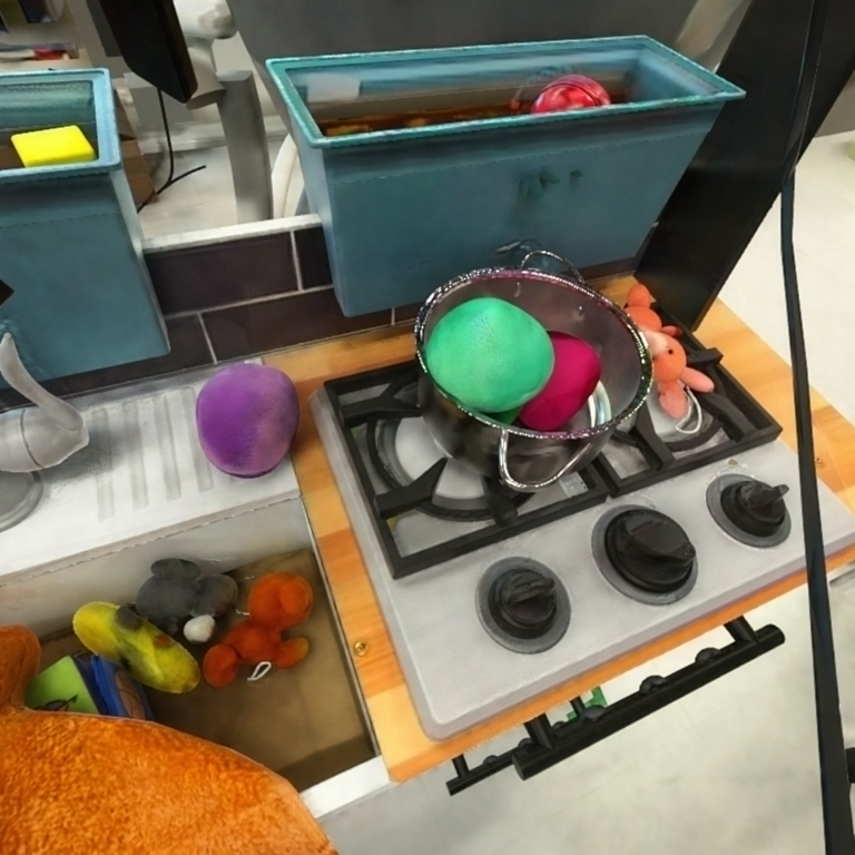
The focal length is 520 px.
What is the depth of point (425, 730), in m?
0.25
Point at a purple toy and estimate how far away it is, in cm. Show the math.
Location: (231, 413)
Edge pixels: (247, 362), (247, 478)
Span in the image = 478 - 362 = 116 px
Physical span ~ 6.8 cm
Distance = focal length * physical span / span in the image = 520 * 6.8 / 116 = 30.5 cm
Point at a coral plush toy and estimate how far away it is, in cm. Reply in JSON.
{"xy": [668, 359], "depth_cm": 33.5}
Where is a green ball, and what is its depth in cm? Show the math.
Location: (469, 354)
Edge pixels: (440, 319), (540, 390)
Span in the image = sqrt((540 - 440)**2 + (390 - 319)**2) = 123 px
Physical span ~ 6.1 cm
Distance = focal length * physical span / span in the image = 520 * 6.1 / 123 = 25.8 cm
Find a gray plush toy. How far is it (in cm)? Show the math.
Location: (167, 603)
Edge pixels: (147, 580), (218, 616)
Span in the image = sqrt((218 - 147)**2 + (616 - 580)**2) = 80 px
Physical span ~ 5.1 cm
Distance = focal length * physical span / span in the image = 520 * 5.1 / 80 = 33.1 cm
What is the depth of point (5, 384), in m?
0.28
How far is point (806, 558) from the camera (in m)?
0.12
